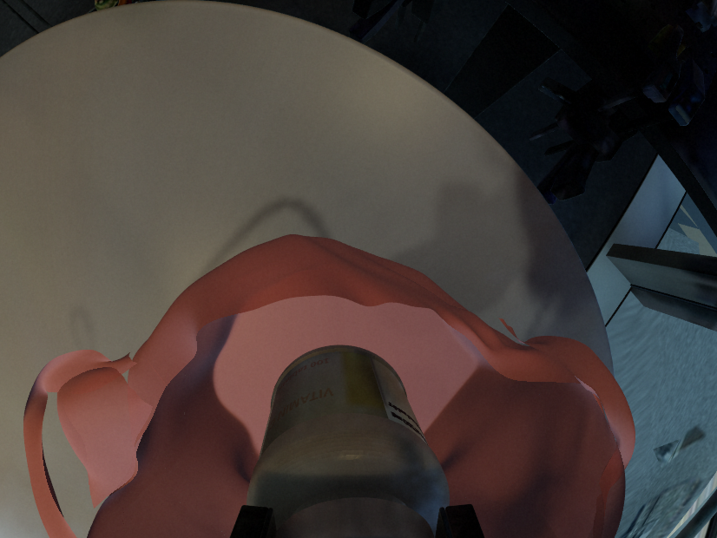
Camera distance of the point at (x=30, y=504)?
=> 29.3 centimetres
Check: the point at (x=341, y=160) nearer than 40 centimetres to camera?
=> Yes
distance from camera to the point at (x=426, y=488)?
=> 8.9 centimetres
